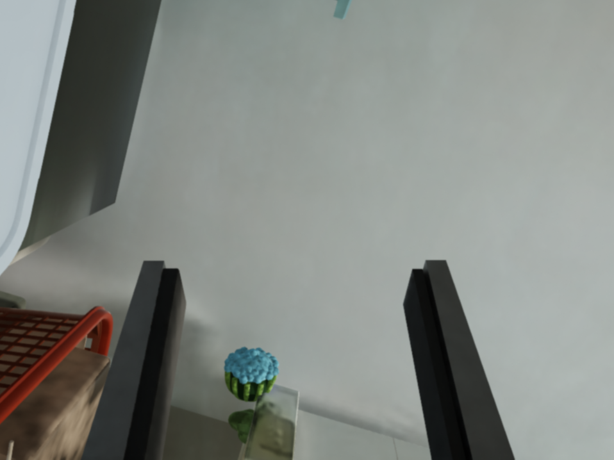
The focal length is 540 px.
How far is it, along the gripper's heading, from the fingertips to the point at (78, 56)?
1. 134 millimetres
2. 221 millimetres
2. 221 millimetres

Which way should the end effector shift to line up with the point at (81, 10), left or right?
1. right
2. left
2. left

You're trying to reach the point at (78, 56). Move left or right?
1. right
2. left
2. left

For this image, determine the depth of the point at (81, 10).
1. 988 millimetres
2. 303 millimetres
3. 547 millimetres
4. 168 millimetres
2. 303 millimetres

